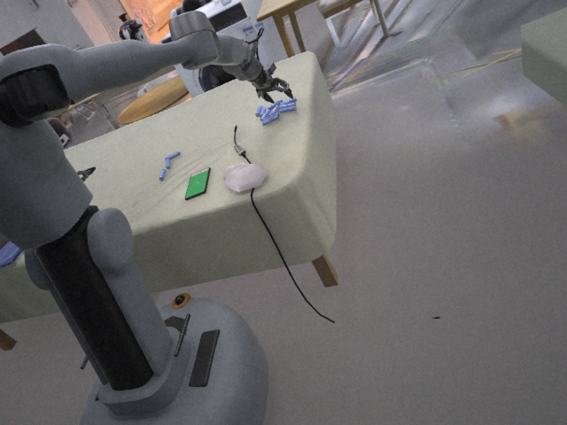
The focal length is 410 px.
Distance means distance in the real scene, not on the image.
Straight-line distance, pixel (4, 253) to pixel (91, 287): thirty-six inches.
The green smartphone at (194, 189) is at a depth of fifty-four inches.
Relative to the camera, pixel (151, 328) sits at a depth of forty-three inches.
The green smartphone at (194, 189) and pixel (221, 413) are twenty-seven inches apart.
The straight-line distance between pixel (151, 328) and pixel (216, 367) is eight inches.
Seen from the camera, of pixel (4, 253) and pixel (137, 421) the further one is pixel (4, 253).
